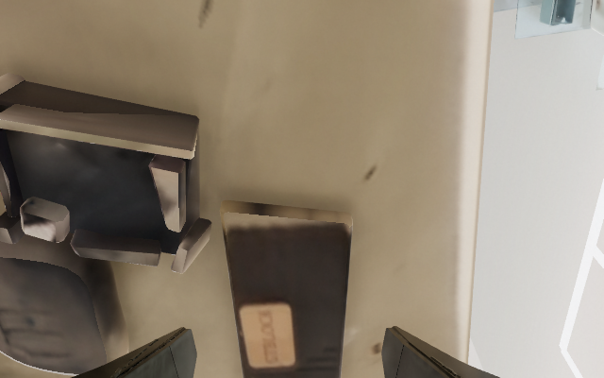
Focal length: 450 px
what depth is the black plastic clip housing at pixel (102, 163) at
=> 9.3 centimeters
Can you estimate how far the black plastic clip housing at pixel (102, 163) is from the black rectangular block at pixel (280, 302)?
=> 6.2 centimeters
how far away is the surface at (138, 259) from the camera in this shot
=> 10.1 centimeters
